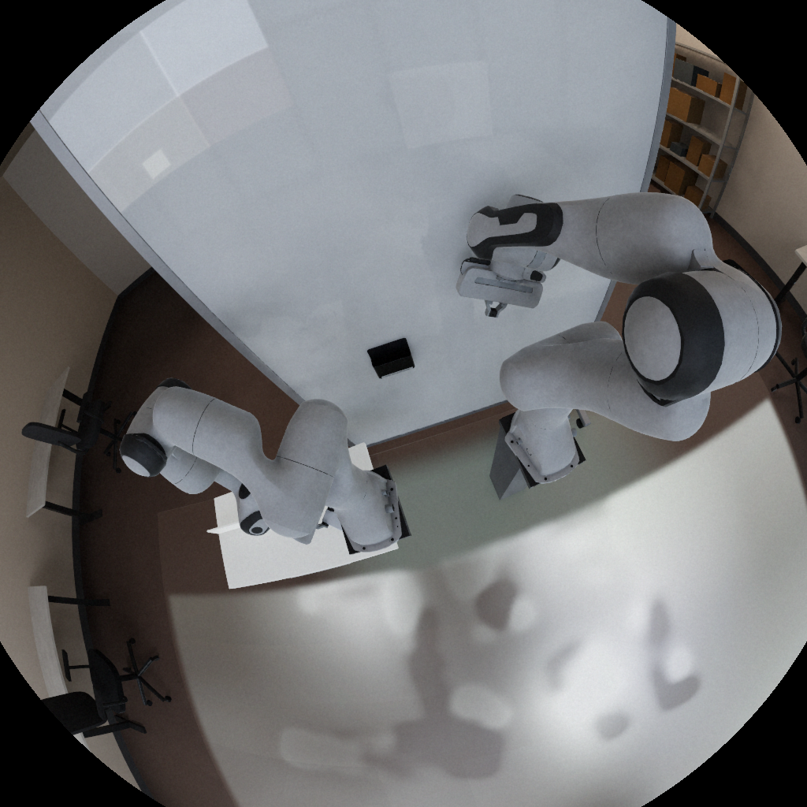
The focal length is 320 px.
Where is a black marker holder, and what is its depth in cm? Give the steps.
Pixel: (381, 357)
Opposite edges: (372, 365), (410, 352)
Apparent size = √((410 - 372)² + (365 - 352)²) = 40 px
Real size ≈ 13.1 cm
Depth = focal length × real size / apparent size = 320 × 13.1 / 40 = 104.8 cm
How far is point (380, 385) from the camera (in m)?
1.17
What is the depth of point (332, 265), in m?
0.66
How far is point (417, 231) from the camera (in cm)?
63.6
